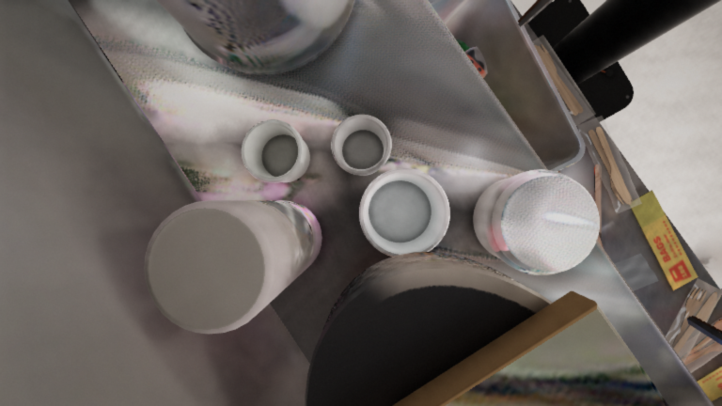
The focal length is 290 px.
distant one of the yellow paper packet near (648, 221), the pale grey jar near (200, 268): The yellow paper packet
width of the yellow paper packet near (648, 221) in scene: 5.2 centimetres
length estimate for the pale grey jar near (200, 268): 10.3 centimetres
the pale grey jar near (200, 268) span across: 6.8 centimetres
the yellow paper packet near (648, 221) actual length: 19.1 centimetres
